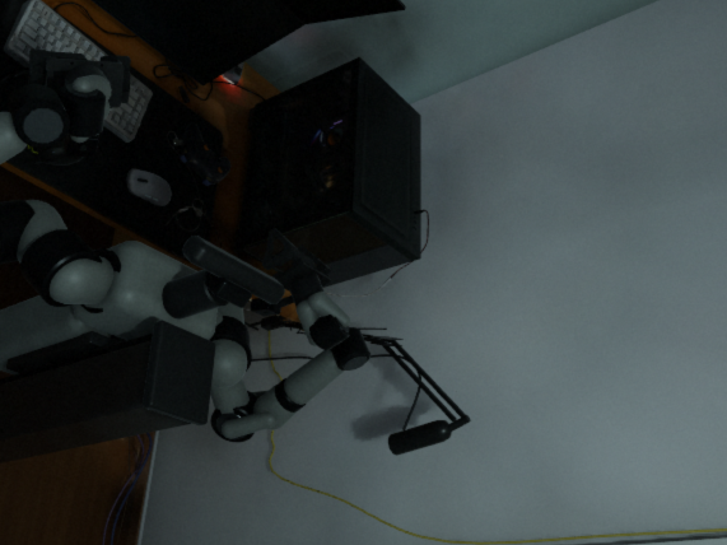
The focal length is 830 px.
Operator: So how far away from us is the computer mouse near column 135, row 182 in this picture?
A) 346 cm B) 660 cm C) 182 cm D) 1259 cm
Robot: C
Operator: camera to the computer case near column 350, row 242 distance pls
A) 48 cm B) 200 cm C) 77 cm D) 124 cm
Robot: B
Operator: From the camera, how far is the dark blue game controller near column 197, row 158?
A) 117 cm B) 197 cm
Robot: B
